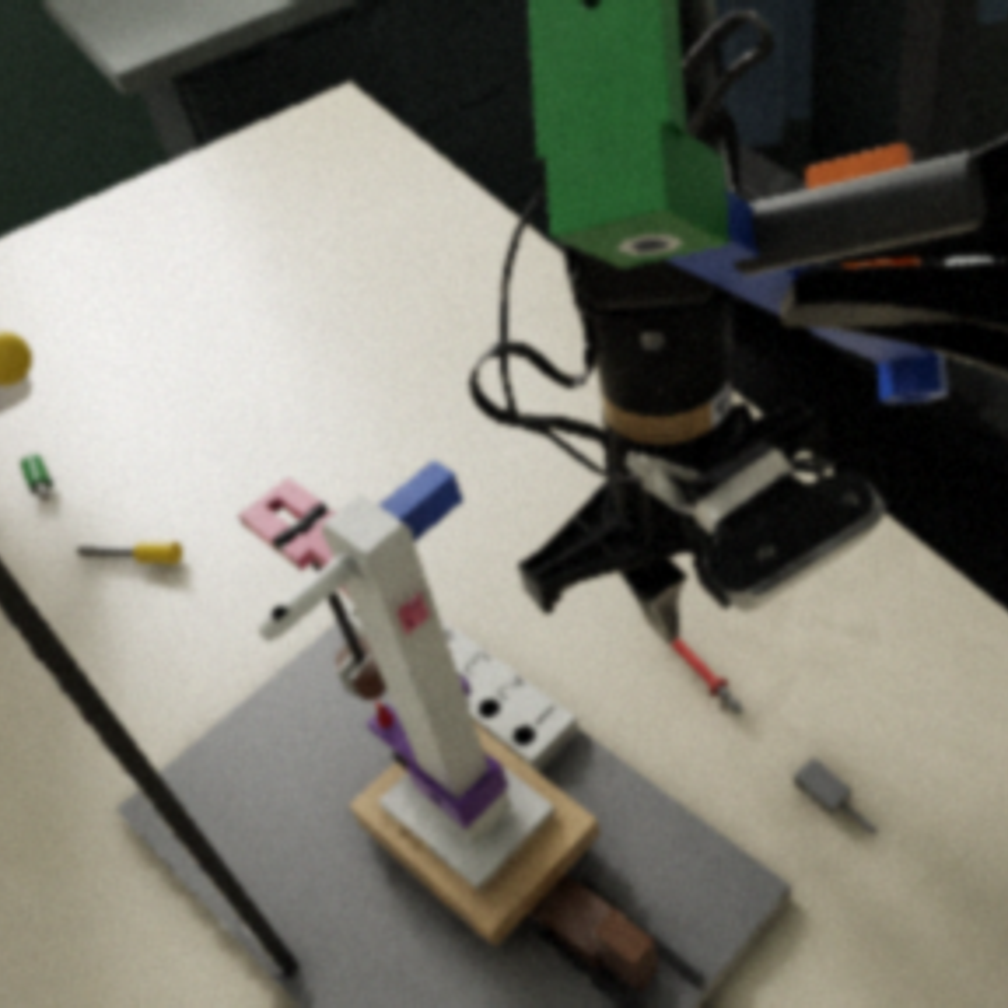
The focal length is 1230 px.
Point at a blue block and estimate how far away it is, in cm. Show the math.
Pixel: (411, 498)
Edge pixels: (399, 520), (454, 475)
Span in pixels = √((454 − 399)² + (520 − 475)²) = 71 px
Real span ≈ 2.7 cm
Depth = focal length × real span / span in pixels = 1230 × 2.7 / 71 = 46.8 cm
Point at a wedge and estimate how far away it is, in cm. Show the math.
Pixel: (617, 950)
Edge pixels: (548, 892), (650, 976)
Span in pixels = √((650 − 548)² + (976 − 892)²) = 132 px
Real span ≈ 6.2 cm
Depth = focal length × real span / span in pixels = 1230 × 6.2 / 132 = 57.8 cm
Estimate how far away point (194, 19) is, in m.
1.308
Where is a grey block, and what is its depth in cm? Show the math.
Pixel: (810, 778)
Edge pixels: (801, 768), (874, 832)
Span in pixels = √((874 − 801)² + (832 − 768)²) = 97 px
Real span ≈ 4.7 cm
Depth = focal length × real span / span in pixels = 1230 × 4.7 / 97 = 59.6 cm
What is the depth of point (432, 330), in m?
0.900
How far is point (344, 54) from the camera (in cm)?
139.7
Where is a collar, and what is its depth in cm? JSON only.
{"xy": [386, 722], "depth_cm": 59.1}
